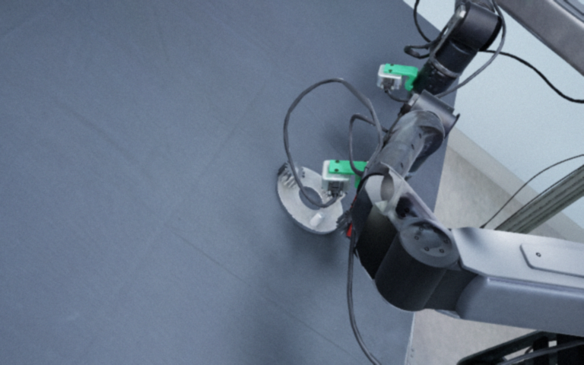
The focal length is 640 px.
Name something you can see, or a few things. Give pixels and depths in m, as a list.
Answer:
- silver carrier (311, 217): 1.095 m

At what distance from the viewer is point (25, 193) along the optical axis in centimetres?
82.6

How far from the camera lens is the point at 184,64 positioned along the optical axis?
115.6cm

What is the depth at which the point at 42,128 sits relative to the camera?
35.46 inches

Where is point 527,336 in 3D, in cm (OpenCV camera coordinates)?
(46.8, 30.6, 127.2)

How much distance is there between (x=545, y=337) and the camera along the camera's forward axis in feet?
4.06

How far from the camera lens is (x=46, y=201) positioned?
836 millimetres

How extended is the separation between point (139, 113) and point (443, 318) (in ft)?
6.24

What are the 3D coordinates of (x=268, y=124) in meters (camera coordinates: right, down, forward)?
(-0.045, -0.108, 1.190)

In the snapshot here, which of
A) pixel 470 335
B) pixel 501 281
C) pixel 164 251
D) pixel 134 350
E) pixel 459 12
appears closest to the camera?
pixel 501 281

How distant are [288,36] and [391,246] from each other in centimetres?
87.3

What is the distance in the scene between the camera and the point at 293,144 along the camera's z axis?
47.16 inches

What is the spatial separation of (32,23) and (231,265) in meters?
0.49

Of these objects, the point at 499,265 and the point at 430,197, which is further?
the point at 430,197

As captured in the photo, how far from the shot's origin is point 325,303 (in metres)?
1.01

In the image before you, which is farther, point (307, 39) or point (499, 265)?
point (307, 39)

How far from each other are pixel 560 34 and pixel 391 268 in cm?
72.3

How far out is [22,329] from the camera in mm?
724
